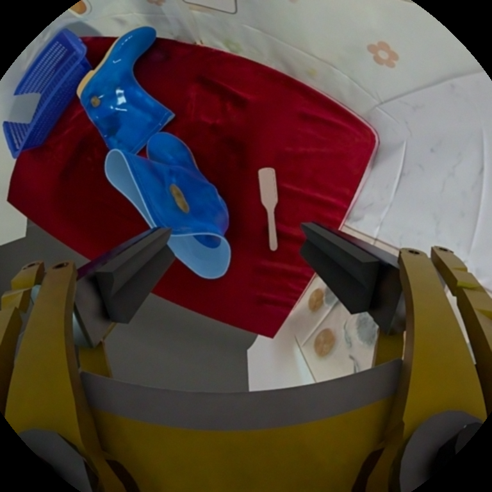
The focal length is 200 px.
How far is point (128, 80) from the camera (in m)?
0.293
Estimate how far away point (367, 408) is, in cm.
1.4
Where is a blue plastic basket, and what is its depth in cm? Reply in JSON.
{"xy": [45, 129], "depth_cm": 30.6}
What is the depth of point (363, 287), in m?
0.062
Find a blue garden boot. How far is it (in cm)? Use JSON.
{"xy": [155, 173], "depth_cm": 20.7}
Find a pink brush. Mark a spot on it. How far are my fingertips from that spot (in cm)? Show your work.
Where the fingertips would meet: at (236, 236), depth ~ 13.4 cm
Pink brush: at (271, 198), depth ~ 40.3 cm
Forward = object depth - fingertip depth = 40.3 - 13.4 = 26.9 cm
Right of the fingertips ~ 5.8 cm
Down from the fingertips ~ -8.8 cm
Distance = sqrt(forward**2 + right**2 + down**2) = sqrt(26.9**2 + 5.8**2 + (-8.8)**2) = 28.9 cm
